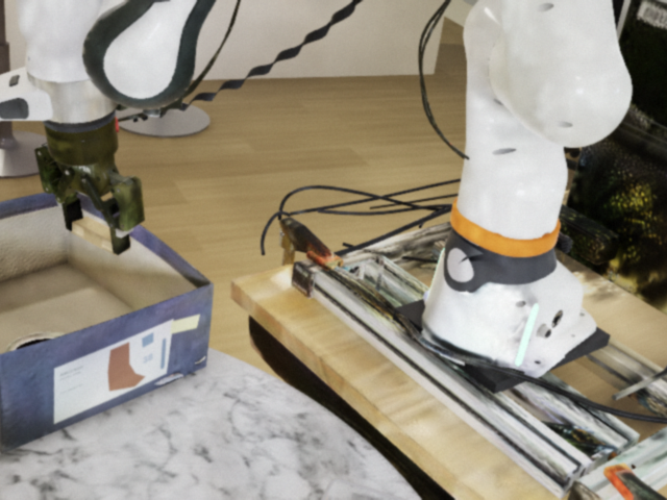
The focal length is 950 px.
How far is the wooden block seen at 103,236 from where the picture was taken?
=> 1099 mm
Compared with the spot at pixel 124,349, is the spot at pixel 607,19 farther from the camera? Yes or no?
=> No
Find the distance between the spot at pixel 488,410 and the camera.
=> 1005 mm
Let me know the depth of the spot at pixel 592,391.
=> 1133 mm
Tell me the distance from the camera to the spot at pixel 489,120.
=> 987 mm
How far away from the viewer does the spot at pixel 110,58 sit?
=> 848 mm
Estimate the camera's range to the spot at pixel 82,479.
=> 972 mm
